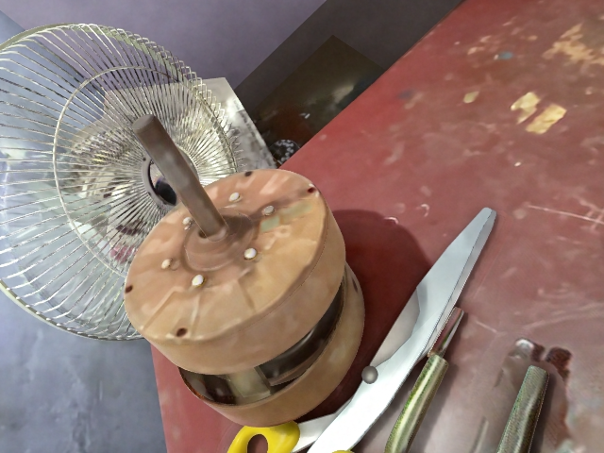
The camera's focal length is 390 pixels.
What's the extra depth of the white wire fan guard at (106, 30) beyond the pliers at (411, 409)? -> 14.4 inches.
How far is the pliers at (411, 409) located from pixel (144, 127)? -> 7.8 inches.
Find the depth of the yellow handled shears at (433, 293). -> 9.7 inches.
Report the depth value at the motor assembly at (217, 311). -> 7.7 inches.
